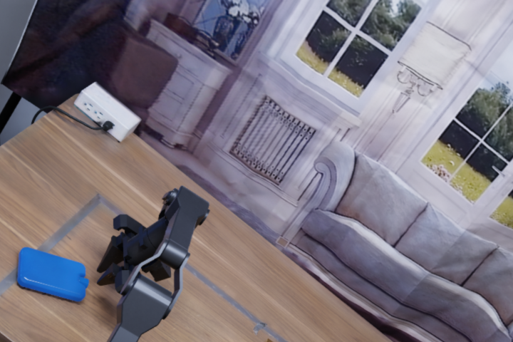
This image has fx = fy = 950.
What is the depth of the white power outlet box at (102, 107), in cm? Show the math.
True size ≈ 14.7 cm
Edges: (82, 91), (131, 132)
Apparent size = √((131 - 82)² + (132 - 91)²) = 64 px
Distance from the camera = focal length · true size / apparent size = 950 · 14.7 / 64 = 218.2 cm
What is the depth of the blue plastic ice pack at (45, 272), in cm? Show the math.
True size ≈ 13.8 cm
Edges: (18, 265), (88, 284)
Apparent size = √((88 - 18)² + (284 - 265)²) = 73 px
Distance from the camera = focal length · true size / apparent size = 950 · 13.8 / 73 = 179.6 cm
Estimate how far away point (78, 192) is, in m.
2.02
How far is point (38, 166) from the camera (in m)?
2.00
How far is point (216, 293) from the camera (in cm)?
207.7
